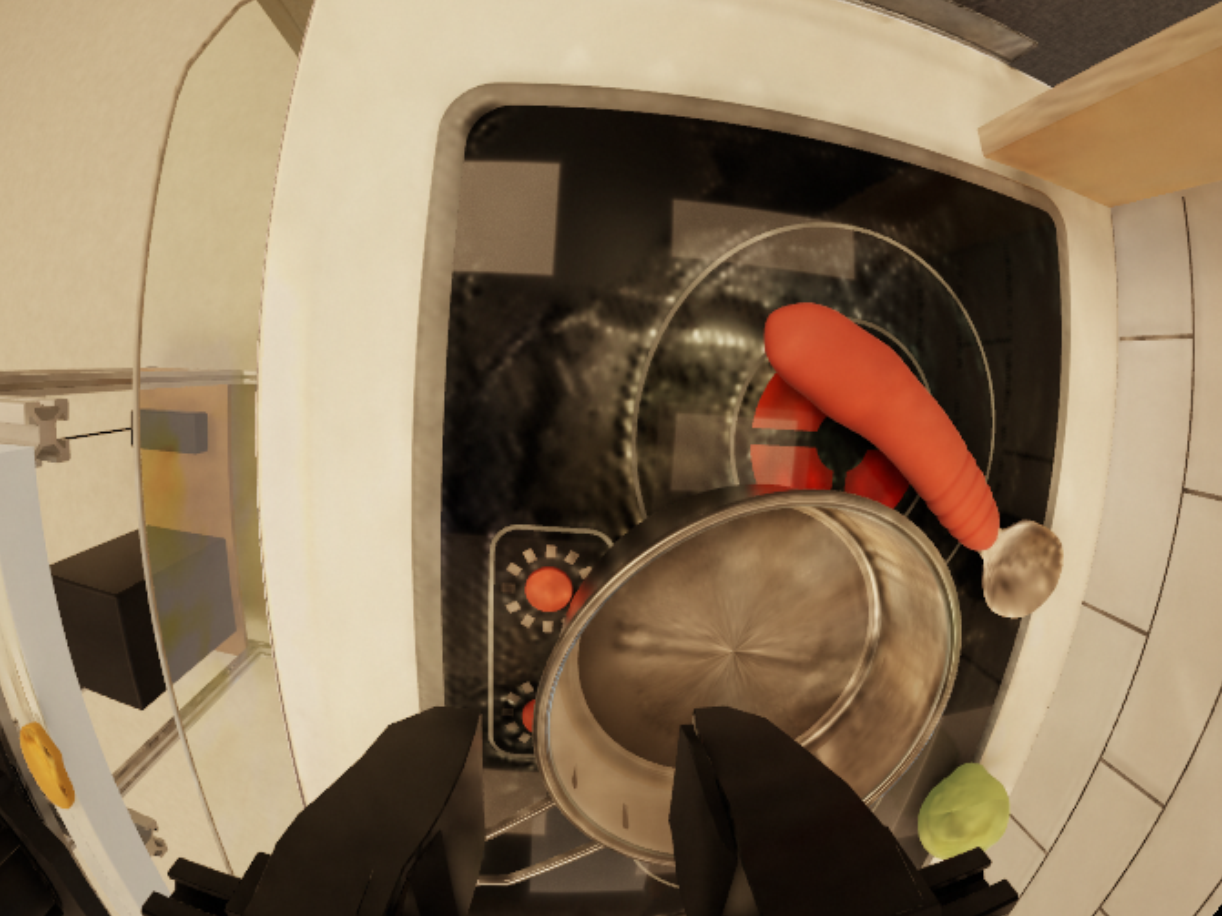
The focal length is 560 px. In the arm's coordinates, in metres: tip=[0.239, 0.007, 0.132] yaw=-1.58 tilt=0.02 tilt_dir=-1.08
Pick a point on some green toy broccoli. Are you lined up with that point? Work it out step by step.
Green toy broccoli: pixel (951, 804)
Where the gripper would land: (571, 633)
Offset right in the picture ≈ 0.127 m
Offset up in the picture ≈ -0.075 m
Picture right, in the arm's axes = (cos(yaw), sin(yaw)) = (cos(-1.58), sin(-1.58)) = (-0.009, -1.000)
Picture up, in the arm's axes = (-sin(yaw), cos(yaw)) = (1.000, -0.009)
Move = offset right · picture right + offset up · picture up = 0.127 · (-0.009, -1.000) + (-0.075) · (1.000, -0.009) = (-0.076, -0.126) m
Goal = tip + move = (0.239, 0.007) + (-0.076, -0.126) = (0.163, -0.119) m
Length of the move = √((-0.076)² + (-0.126)²) = 0.147 m
Lined up (within 0.02 m)? 0.147 ≥ 0.02, so no
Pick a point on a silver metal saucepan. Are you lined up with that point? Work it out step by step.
Silver metal saucepan: pixel (716, 569)
Where the gripper would land: (571, 633)
Offset right in the picture ≈ 0.035 m
Offset up in the picture ≈ 0.015 m
Picture right, in the arm's axes = (cos(yaw), sin(yaw)) = (cos(-1.58), sin(-1.58)) = (-0.009, -1.000)
Picture up, in the arm's axes = (-sin(yaw), cos(yaw)) = (1.000, -0.009)
Move = offset right · picture right + offset up · picture up = 0.035 · (-0.009, -1.000) + 0.015 · (1.000, -0.009) = (0.015, -0.035) m
Goal = tip + move = (0.239, 0.007) + (0.015, -0.035) = (0.254, -0.028) m
Length of the move = √(0.015² + (-0.035)²) = 0.038 m
Lined up (within 0.02 m)? 0.038 ≥ 0.02, so no
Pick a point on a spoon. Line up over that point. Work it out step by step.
Spoon: pixel (869, 376)
Where the gripper would land: (571, 633)
Offset right in the picture ≈ 0.065 m
Offset up in the picture ≈ 0.062 m
Picture right, in the arm's axes = (cos(yaw), sin(yaw)) = (cos(-1.58), sin(-1.58)) = (-0.009, -1.000)
Picture up, in the arm's axes = (-sin(yaw), cos(yaw)) = (1.000, -0.009)
Move = offset right · picture right + offset up · picture up = 0.065 · (-0.009, -1.000) + 0.062 · (1.000, -0.009) = (0.061, -0.066) m
Goal = tip + move = (0.239, 0.007) + (0.061, -0.066) = (0.300, -0.059) m
Length of the move = √(0.061² + (-0.066)²) = 0.090 m
Lined up before the move (within 0.02 m)? 0.090 ≥ 0.02, so no
